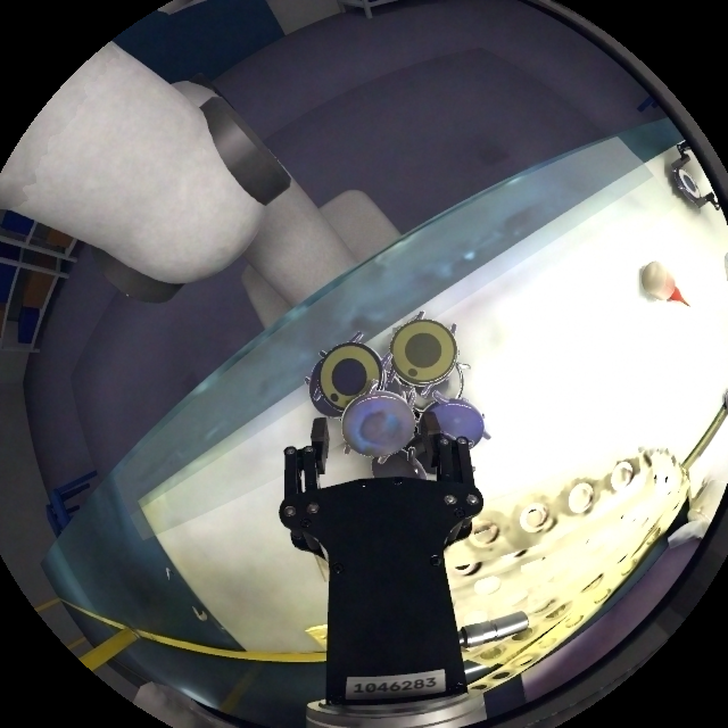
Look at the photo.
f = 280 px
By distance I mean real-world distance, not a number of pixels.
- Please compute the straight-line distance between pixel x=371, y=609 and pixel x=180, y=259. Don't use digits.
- two hundred eleven millimetres
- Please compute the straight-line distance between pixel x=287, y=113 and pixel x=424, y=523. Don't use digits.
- one thousand eight hundred seventy-one millimetres
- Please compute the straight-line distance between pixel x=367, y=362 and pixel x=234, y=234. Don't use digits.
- one hundred twenty-nine millimetres
